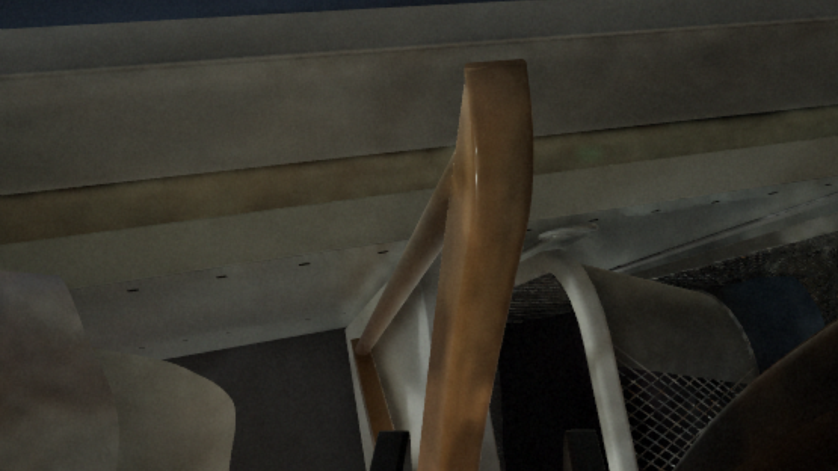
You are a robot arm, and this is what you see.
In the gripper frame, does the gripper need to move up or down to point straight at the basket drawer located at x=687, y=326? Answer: Down
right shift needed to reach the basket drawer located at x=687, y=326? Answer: Yes
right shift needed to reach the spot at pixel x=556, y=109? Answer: Yes
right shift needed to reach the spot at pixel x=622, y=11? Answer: Yes
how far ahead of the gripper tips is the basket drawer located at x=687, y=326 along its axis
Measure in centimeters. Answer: 16.0 centimeters
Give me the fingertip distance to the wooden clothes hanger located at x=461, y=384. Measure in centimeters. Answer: 2.5 centimeters
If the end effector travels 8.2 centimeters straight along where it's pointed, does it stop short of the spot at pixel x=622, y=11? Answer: No
